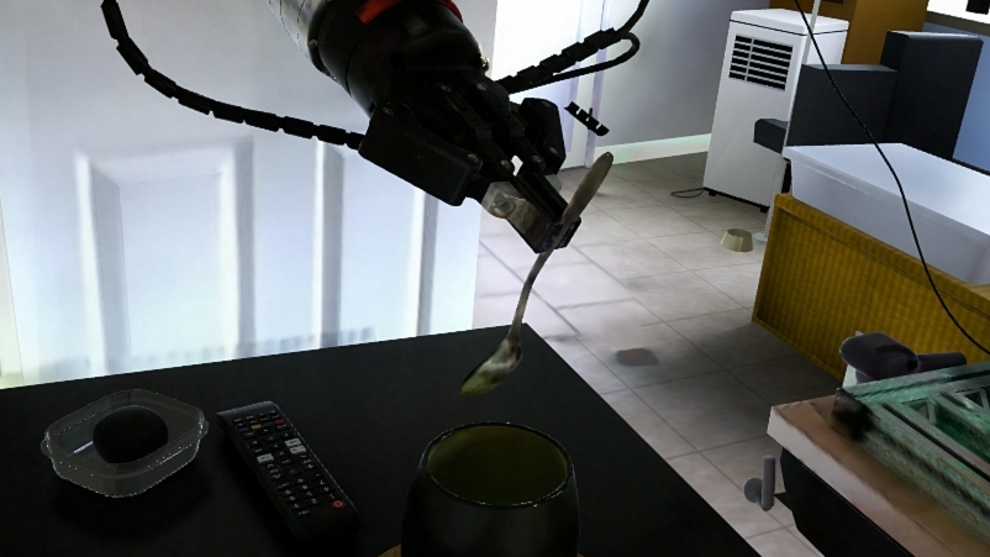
Input: The black remote control — how wide is it in reality?
A: 0.9in B: 1.8in
Output: B
Input: Checking: how far is the black mug located at (498, 540) from the black remote control located at (317, 504)?
A: 2.3in B: 7.5in C: 4.1in
Output: B
Input: When you look at this picture and think about how far things are from the camera, which would you say is nearer, the black remote control or the silver spoon?
A: the black remote control B: the silver spoon
Output: B
